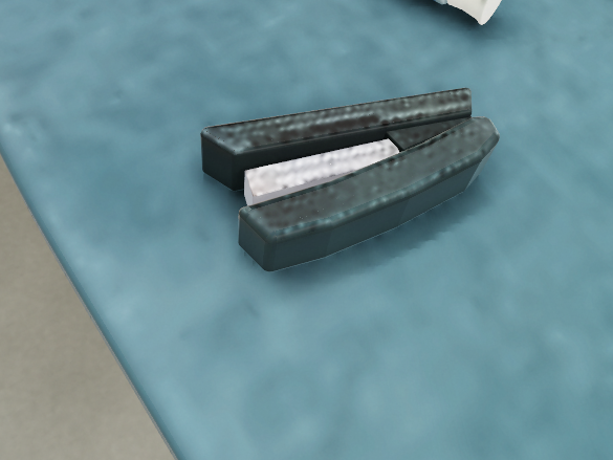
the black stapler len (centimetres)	10.1
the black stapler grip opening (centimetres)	5.7
